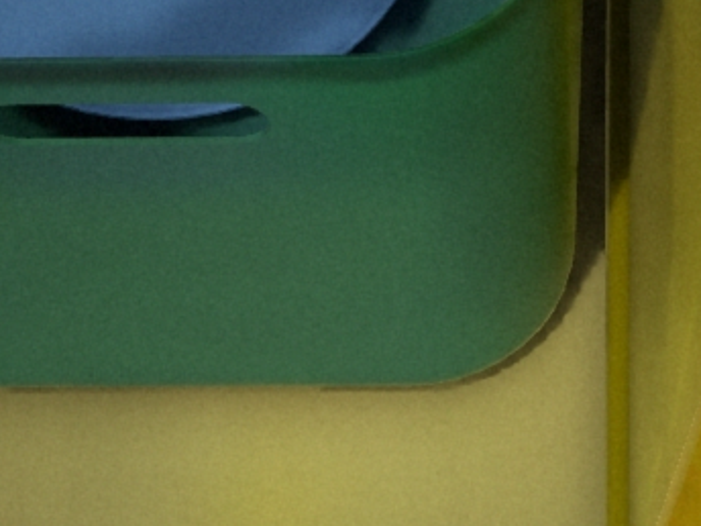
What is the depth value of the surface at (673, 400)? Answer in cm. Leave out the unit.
112
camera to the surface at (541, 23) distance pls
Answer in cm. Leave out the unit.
109
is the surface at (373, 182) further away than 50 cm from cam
Yes
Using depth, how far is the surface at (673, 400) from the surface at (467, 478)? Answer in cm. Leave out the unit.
12
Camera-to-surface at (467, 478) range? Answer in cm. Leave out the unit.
122
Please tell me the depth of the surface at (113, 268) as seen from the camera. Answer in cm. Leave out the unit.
117
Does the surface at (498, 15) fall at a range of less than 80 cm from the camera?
No
